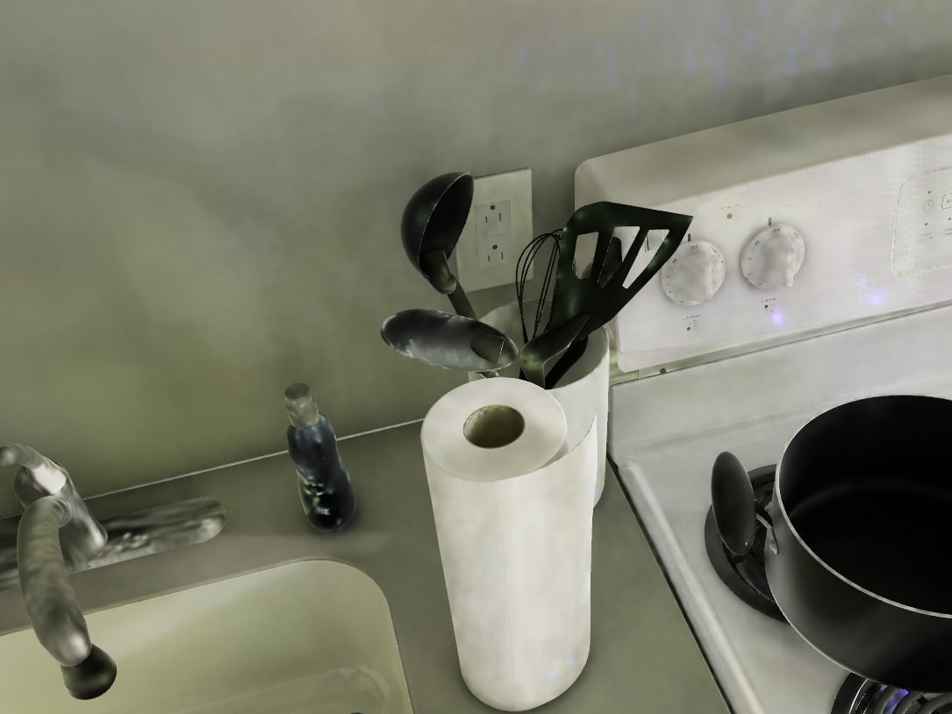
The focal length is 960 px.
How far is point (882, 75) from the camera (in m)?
0.861
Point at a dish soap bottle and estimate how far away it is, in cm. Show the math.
Location: (312, 439)
Edge pixels: (293, 463), (338, 451)
Apparent size = √((338 − 293)² + (463 − 451)²) = 47 px
Physical size ≈ 4.4 cm
Distance from the camera = focal length × physical size ÷ apparent size = 960 × 4.4 ÷ 47 = 89.9 cm
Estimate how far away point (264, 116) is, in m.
0.744
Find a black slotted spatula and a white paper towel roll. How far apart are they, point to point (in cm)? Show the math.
Black slotted spatula: at (590, 307), depth ≈ 77.3 cm
White paper towel roll: at (494, 459), depth ≈ 58.1 cm
Offset in the image plane ≈ 14.4 cm
Depth offset = 77.3 − 58.1 = 19.2 cm
Straight-line distance = √(offset in the image plane² + depth offset²) = √(14.4² + 19.2²) = 24.0 cm
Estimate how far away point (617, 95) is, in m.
0.808
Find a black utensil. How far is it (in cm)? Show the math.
Location: (486, 350)
Edge pixels: (443, 368), (455, 314)
Apparent size = √((455 − 443)² + (368 − 314)²) = 55 px
Physical size ≈ 4.1 cm
Distance from the camera = focal length × physical size ÷ apparent size = 960 × 4.1 ÷ 55 = 71.6 cm
